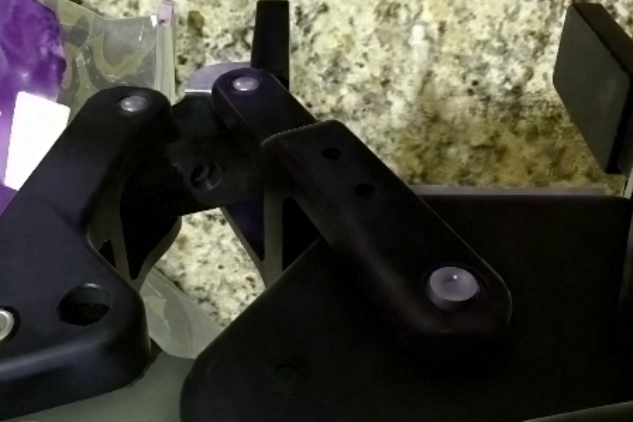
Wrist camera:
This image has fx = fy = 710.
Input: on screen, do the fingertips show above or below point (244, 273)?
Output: Above.
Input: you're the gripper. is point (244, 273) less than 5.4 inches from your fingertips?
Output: No.
